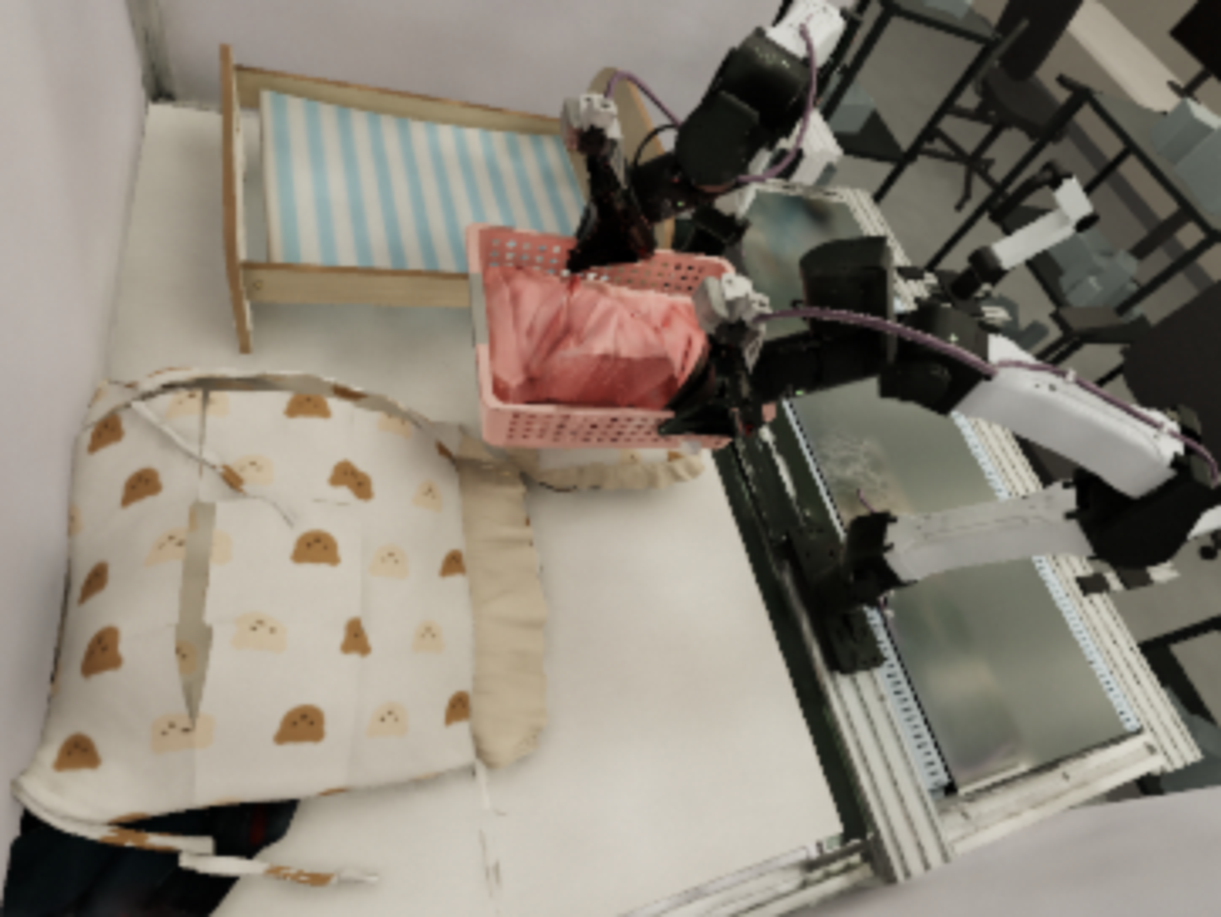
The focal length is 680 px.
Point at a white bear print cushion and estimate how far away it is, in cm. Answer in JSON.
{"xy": [379, 625], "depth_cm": 60.1}
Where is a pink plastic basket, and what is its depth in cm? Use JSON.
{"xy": [605, 416], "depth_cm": 63.0}
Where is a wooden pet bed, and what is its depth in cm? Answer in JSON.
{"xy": [406, 214], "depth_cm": 89.8}
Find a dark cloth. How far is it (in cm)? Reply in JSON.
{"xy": [59, 861], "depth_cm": 46.8}
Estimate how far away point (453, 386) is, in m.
0.88
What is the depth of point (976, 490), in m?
1.15
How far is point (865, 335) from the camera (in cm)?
58.6
